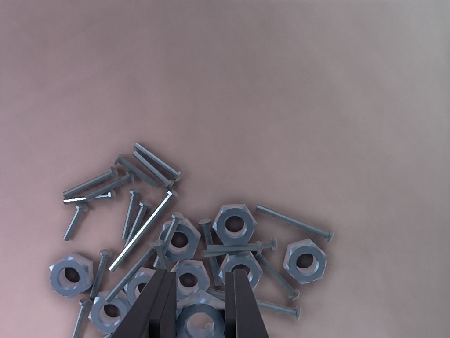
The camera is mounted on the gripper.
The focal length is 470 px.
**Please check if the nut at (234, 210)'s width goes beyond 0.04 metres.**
no

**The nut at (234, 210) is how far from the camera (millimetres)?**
approx. 211 millimetres

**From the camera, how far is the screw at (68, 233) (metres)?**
approx. 0.218 metres

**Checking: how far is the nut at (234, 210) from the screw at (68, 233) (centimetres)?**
approx. 7.8 centimetres

